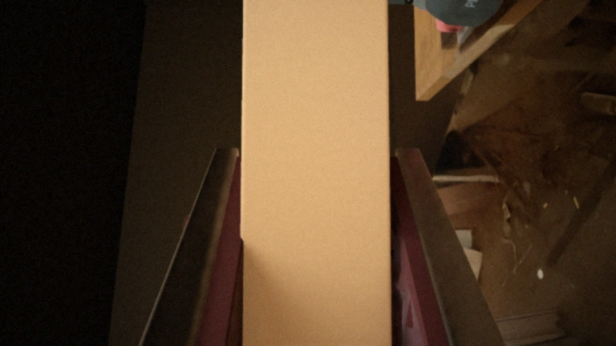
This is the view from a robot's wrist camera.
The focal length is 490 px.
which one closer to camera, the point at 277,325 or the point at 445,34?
The point at 277,325
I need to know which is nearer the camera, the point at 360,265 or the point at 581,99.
The point at 360,265
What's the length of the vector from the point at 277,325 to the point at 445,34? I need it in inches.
Approximately 22.2 in
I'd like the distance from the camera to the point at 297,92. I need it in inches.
Approximately 2.4 in
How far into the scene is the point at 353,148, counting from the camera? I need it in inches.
Approximately 2.4 in
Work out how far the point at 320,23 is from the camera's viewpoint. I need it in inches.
Approximately 2.5 in
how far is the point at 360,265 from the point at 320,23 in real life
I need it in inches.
Approximately 1.2 in
